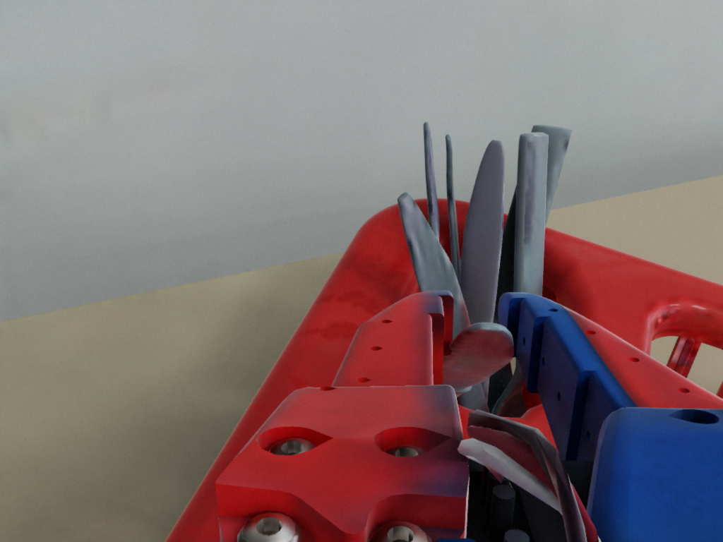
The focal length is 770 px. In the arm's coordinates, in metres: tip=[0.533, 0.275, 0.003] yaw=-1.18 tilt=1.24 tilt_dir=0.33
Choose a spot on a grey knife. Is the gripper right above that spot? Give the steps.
Grey knife: at (484, 202)
Where the gripper would land: (383, 409)
Error right in the image ≈ 0.027 m
Error up in the image ≈ 0.062 m
Image right, in the arm's axes = (cos(yaw), sin(yaw)) = (cos(-1.18), sin(-1.18)) = (0.381, -0.925)
Image up, in the arm's axes = (-sin(yaw), cos(yaw)) = (0.925, 0.381)
Move = error right · image right + error up · image up = 0.027 · (0.381, -0.925) + 0.062 · (0.925, 0.381) = (0.068, -0.001) m
New position = tip + move = (0.533, 0.275) + (0.068, -0.001) = (0.601, 0.274) m
Distance to move = √(0.068² + (-0.001)²) = 0.068 m
Lined up (within 0.02 m)? 0.068 ≥ 0.02, so no
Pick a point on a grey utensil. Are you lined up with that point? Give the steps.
Grey utensil: at (534, 244)
Where the gripper would land: (383, 409)
Error right in the image ≈ 0.043 m
Error up in the image ≈ 0.056 m
Image right, in the arm's axes = (cos(yaw), sin(yaw)) = (cos(-1.18), sin(-1.18)) = (0.381, -0.925)
Image up, in the arm's axes = (-sin(yaw), cos(yaw)) = (0.925, 0.381)
Move = error right · image right + error up · image up = 0.043 · (0.381, -0.925) + 0.056 · (0.925, 0.381) = (0.068, -0.018) m
New position = tip + move = (0.533, 0.275) + (0.068, -0.018) = (0.601, 0.257) m
Distance to move = √(0.068² + (-0.018)²) = 0.070 m
Lined up (within 0.02 m)? 0.070 ≥ 0.02, so no
